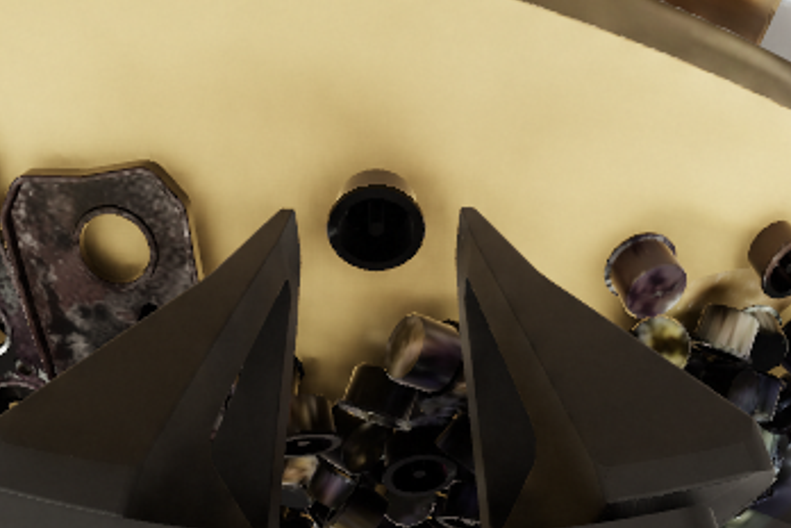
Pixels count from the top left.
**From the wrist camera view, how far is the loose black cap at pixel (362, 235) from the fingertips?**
0.011 m

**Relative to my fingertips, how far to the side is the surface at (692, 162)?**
0.076 m right

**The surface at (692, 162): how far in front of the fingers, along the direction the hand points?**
0.014 m

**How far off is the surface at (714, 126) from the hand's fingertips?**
0.083 m

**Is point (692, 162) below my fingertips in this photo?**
no

